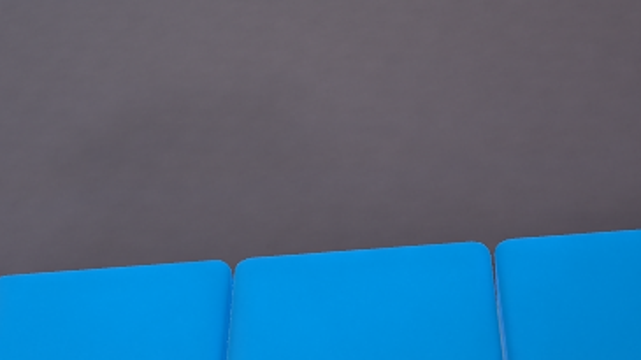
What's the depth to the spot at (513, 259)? 0.183 m.
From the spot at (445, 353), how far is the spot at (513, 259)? 0.020 m.
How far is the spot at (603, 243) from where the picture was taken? 0.183 m.
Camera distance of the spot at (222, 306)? 0.183 m.
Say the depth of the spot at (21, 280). 0.192 m.
